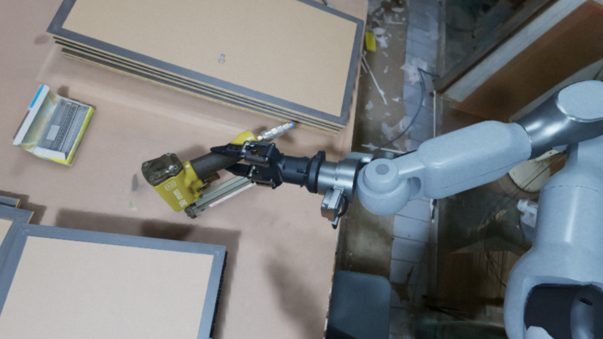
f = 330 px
Which has the lower depth value, the yellow black nail gun @ (177, 183) or the spot at pixel (224, 136)?
(A) the yellow black nail gun @ (177, 183)
(B) the spot at pixel (224, 136)
-> (A) the yellow black nail gun @ (177, 183)
Less than 1700 mm between the lens and the spot at pixel (141, 78)?
(A) No
(B) Yes
-> (B) Yes
What is the depth value of the spot at pixel (378, 122)?
(A) 1197 mm
(B) 736 mm
(C) 1947 mm
-> (C) 1947 mm
how much further back is the spot at pixel (465, 204) compared to the spot at pixel (490, 276)
(A) 516 mm
(B) 327 mm
-> (A) 516 mm
Roughly how far is the yellow black nail gun @ (177, 183) from the spot at pixel (465, 204) in the actual scene?
(A) 975 mm
(B) 1824 mm
-> (B) 1824 mm
Does the spot at pixel (139, 210) fall at a range of less than 300 mm from the camera?
(A) No
(B) Yes
-> (A) No
Checking: how far is the spot at pixel (144, 221) from my camera right now?
(A) 214 mm
(B) 682 mm
(C) 382 mm
(D) 1217 mm
-> (B) 682 mm
dist the spot at pixel (224, 136) to the spot at pixel (490, 276)?
(A) 724 mm
(B) 1347 mm
-> (B) 1347 mm
